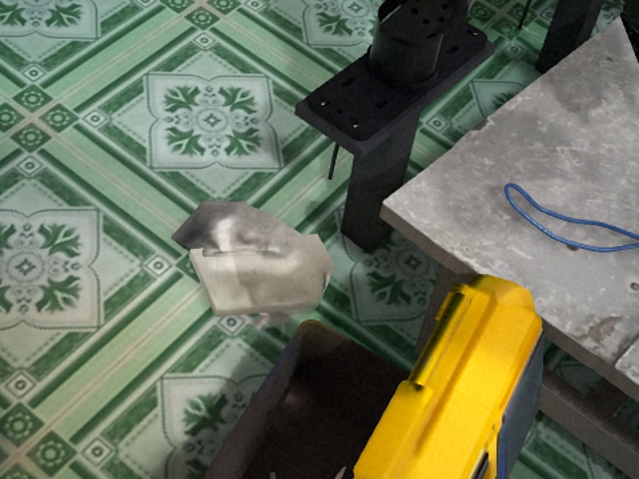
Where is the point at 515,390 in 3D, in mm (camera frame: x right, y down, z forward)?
(148, 114, 767)

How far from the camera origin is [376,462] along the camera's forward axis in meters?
0.677

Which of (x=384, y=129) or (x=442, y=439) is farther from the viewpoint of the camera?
(x=384, y=129)

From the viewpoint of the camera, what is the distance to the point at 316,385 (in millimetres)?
1002

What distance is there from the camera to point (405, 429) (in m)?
0.692

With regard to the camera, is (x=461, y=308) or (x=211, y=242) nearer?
(x=461, y=308)

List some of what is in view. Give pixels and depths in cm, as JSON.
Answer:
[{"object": "blue wires", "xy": [514, 205], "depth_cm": 84.4}]

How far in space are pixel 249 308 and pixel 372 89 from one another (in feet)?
0.884

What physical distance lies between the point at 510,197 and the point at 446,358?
166 millimetres

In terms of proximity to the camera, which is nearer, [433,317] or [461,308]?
[461,308]

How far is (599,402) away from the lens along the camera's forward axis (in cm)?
96.9

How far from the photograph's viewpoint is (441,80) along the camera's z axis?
96.3 cm

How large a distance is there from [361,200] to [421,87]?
0.608 ft

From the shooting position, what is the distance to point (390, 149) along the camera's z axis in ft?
3.303

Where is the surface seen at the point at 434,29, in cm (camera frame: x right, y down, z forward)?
(9.8, -17.9, 86.5)

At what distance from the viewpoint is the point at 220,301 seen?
3.436 feet

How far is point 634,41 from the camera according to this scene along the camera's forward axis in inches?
32.00

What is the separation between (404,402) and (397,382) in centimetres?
22.7
